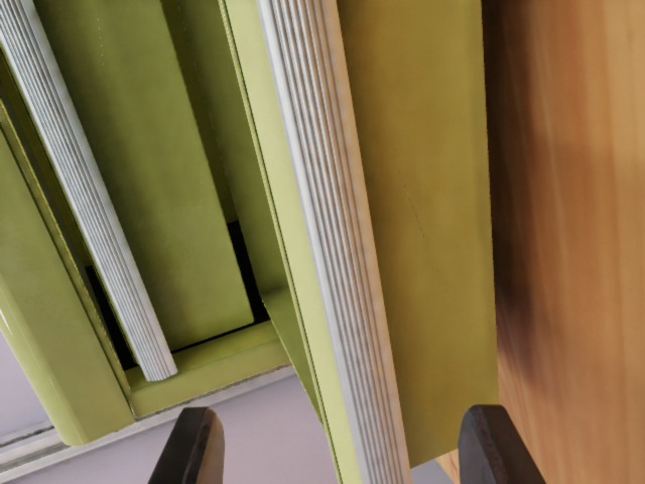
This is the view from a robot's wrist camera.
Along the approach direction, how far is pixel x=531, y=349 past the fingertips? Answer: approx. 0.081 m
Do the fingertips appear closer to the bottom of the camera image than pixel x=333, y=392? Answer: yes
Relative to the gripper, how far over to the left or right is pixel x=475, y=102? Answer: right by 0.034 m
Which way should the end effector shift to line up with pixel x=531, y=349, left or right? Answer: right
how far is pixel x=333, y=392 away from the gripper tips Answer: approx. 0.053 m
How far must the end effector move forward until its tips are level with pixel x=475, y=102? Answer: approx. 0.071 m
